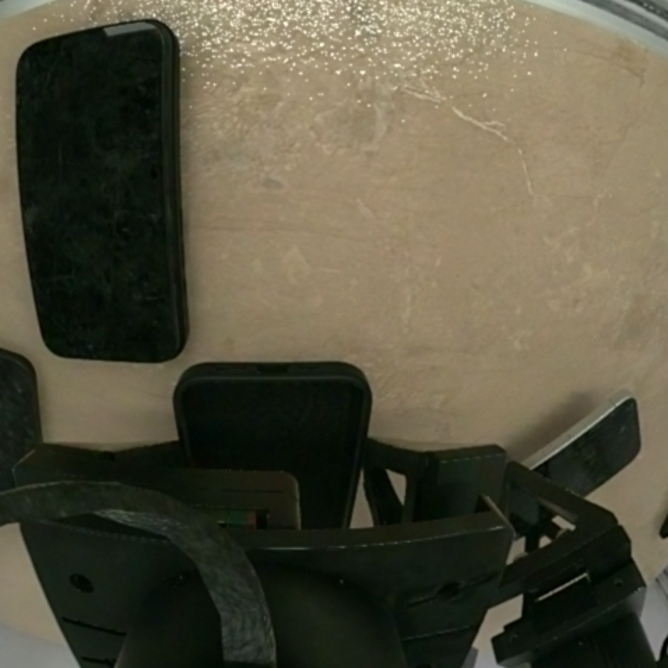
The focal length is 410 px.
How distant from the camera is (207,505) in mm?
74

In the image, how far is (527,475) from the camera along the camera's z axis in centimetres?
18.2

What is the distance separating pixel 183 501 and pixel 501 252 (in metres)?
0.172

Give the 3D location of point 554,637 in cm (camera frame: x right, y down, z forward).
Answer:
(8.8, 11.6, 11.0)

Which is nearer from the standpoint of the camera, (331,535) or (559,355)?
(331,535)

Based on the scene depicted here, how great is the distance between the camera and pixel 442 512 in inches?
3.96

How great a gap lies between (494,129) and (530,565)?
0.602 ft

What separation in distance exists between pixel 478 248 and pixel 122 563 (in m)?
0.182

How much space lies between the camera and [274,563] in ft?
0.213

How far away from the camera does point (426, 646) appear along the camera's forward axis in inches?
2.97

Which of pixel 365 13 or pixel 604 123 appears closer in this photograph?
pixel 365 13

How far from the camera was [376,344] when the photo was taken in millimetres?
197

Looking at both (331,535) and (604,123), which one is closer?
(331,535)

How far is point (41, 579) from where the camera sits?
6.1 cm

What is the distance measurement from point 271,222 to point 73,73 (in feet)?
0.351

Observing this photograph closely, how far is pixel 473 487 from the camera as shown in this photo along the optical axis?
100 millimetres

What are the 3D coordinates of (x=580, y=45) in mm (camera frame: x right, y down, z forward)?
(130, -137, 140)
